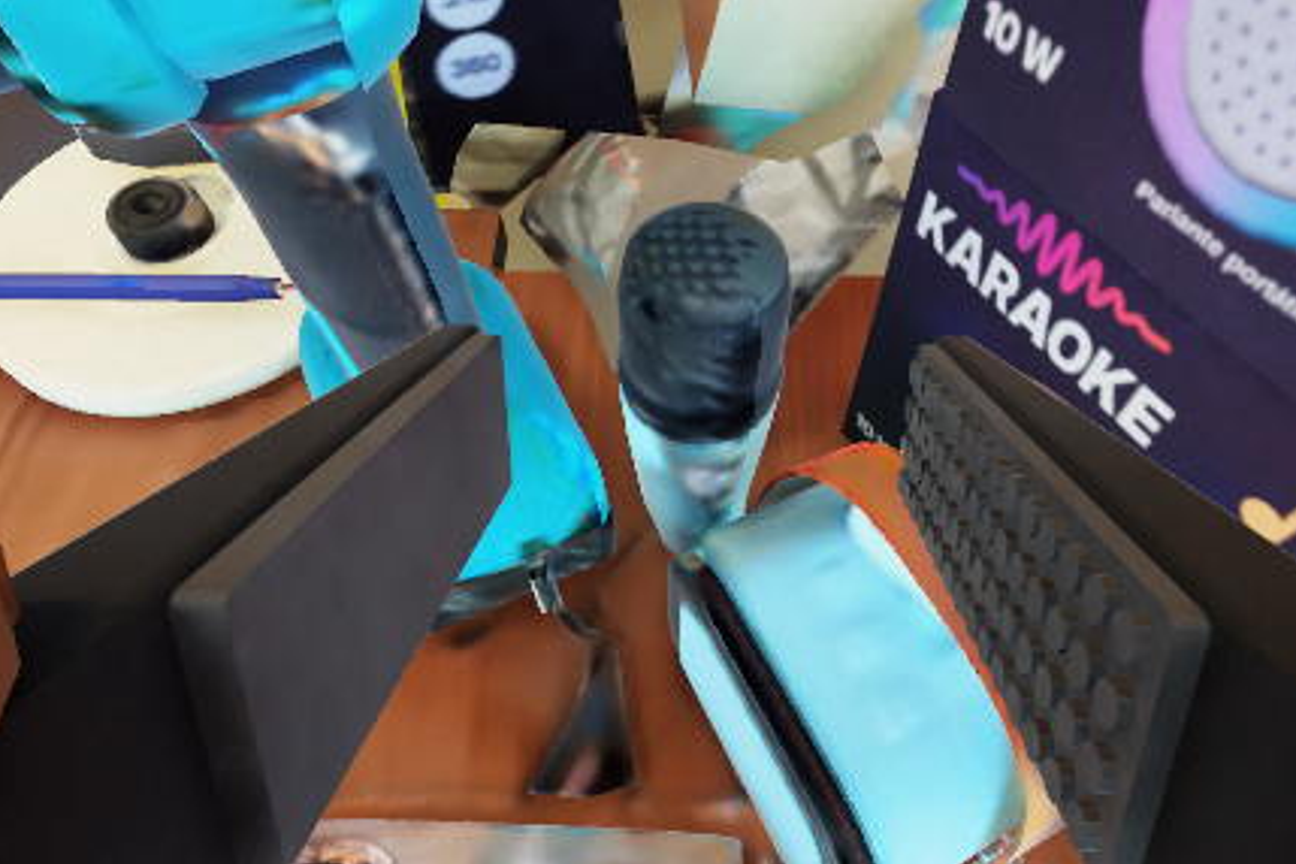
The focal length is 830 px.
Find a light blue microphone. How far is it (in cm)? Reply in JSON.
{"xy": [684, 445], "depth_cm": 19.4}
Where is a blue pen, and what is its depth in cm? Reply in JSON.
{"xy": [67, 285], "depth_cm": 28.8}
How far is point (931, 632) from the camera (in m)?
0.17
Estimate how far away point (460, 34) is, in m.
0.36
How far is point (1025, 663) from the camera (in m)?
0.06
